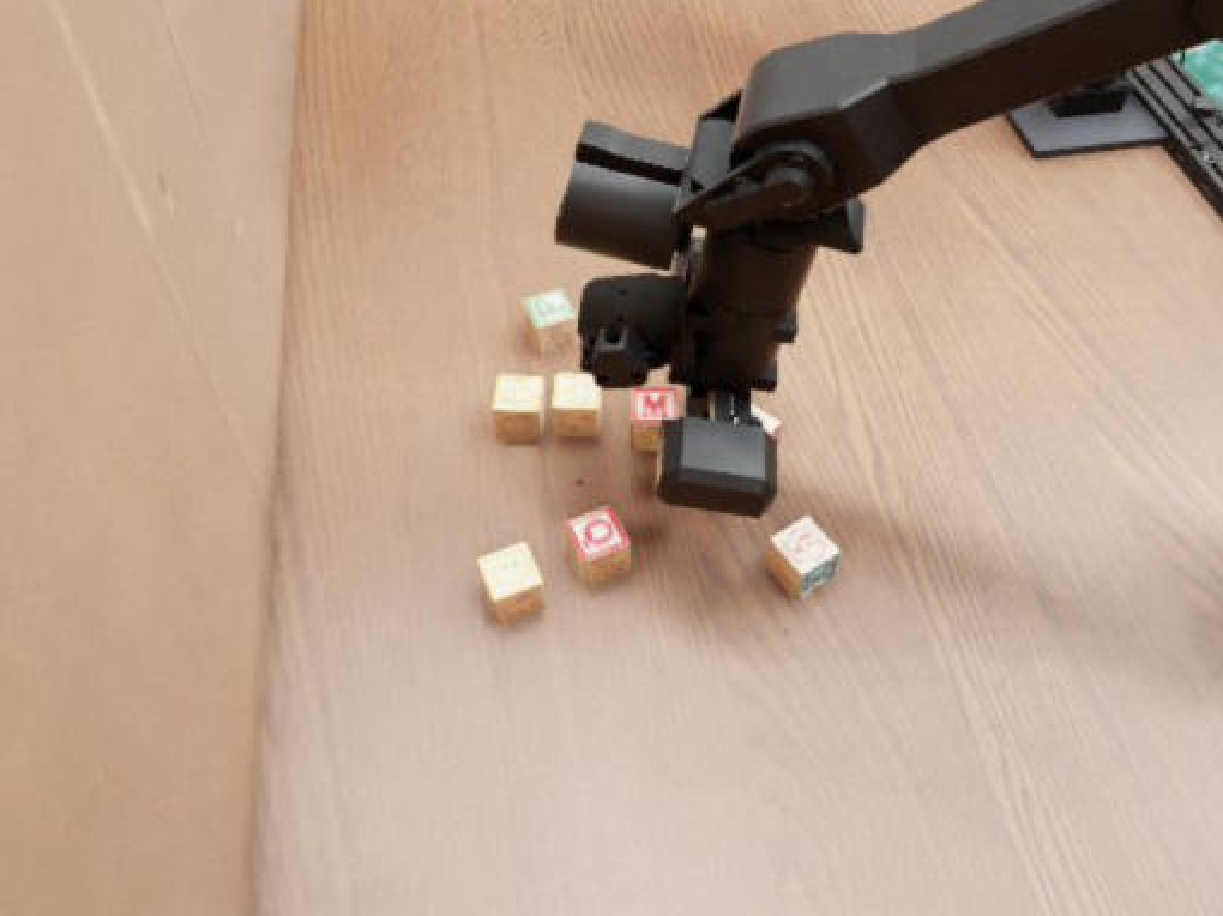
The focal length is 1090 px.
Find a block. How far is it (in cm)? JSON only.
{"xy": [519, 593], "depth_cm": 61.6}
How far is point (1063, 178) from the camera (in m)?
0.923
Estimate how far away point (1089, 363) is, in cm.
78.1
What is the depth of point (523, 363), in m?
0.772
